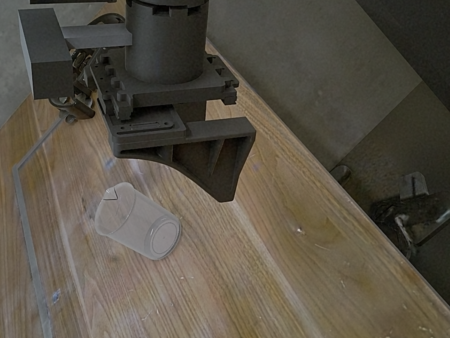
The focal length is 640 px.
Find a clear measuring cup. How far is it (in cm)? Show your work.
Position in the image: (113, 216)
Edge pixels: (100, 202), (178, 239)
Size in pixels = √((178 - 100)² + (239 - 202)²) = 86 px
Real size ≈ 11.6 cm
Depth = focal length × real size / size in pixels = 640 × 11.6 / 86 = 86.3 cm
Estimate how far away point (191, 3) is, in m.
0.411
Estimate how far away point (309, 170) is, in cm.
74.7
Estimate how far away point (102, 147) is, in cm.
112.6
